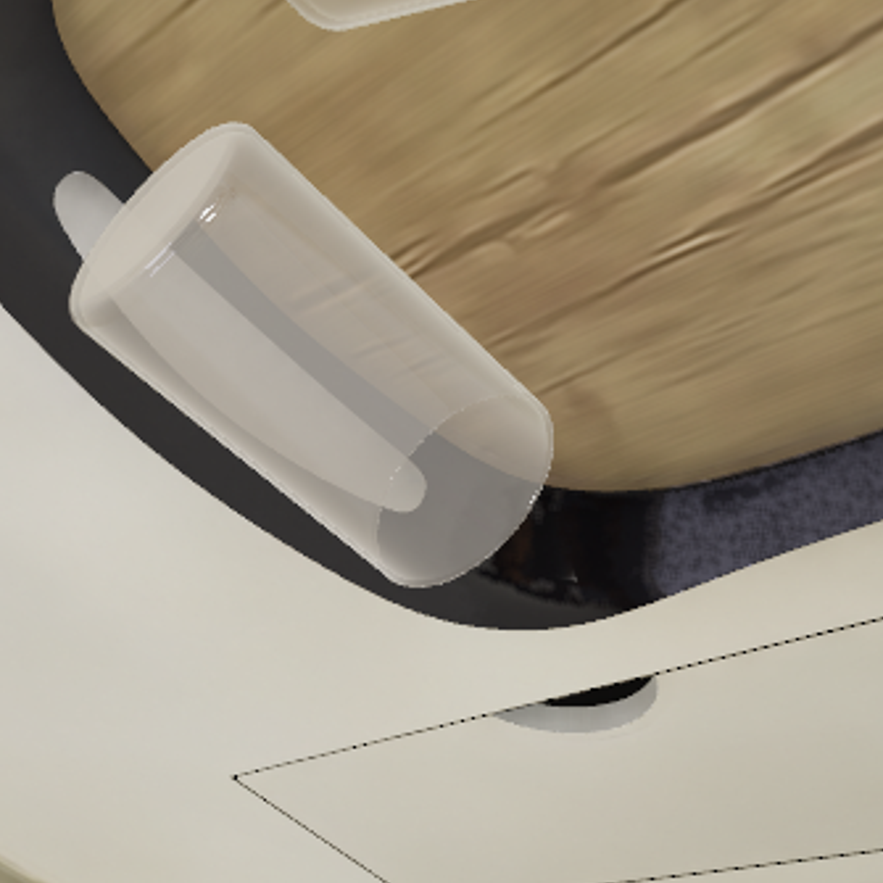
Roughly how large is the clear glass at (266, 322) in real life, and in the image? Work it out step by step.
Physical span ≈ 13.0 cm
Endpoints: (132, 196), (503, 545)
Span in pixels = √((503 - 132)² + (545 - 196)²) = 509 px
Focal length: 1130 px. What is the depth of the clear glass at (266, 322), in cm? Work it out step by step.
Depth = focal length · physical span / span in pixels = 1130 · 13.0 / 509 = 28.9 cm
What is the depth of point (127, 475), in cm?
41.9
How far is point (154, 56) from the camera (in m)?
0.287
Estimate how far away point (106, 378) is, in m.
0.315
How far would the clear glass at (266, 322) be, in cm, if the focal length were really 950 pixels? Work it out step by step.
Depth = focal length · physical span / span in pixels = 950 · 13.0 / 509 = 24.3 cm
